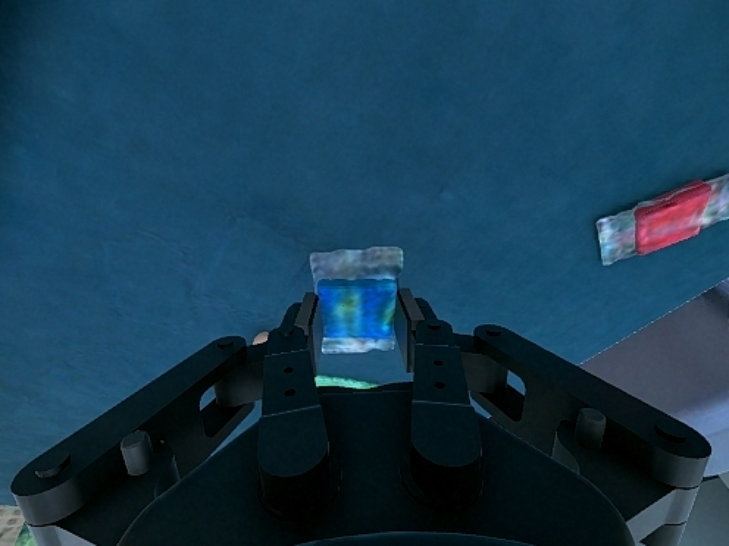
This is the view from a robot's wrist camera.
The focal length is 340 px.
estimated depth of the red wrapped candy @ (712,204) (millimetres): 197
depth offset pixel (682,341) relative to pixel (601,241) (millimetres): 187
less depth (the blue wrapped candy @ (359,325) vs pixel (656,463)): pixel (656,463)
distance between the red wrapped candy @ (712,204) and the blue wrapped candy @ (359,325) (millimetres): 217
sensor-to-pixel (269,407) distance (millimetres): 71
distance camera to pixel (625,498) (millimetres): 63
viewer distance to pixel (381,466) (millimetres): 64
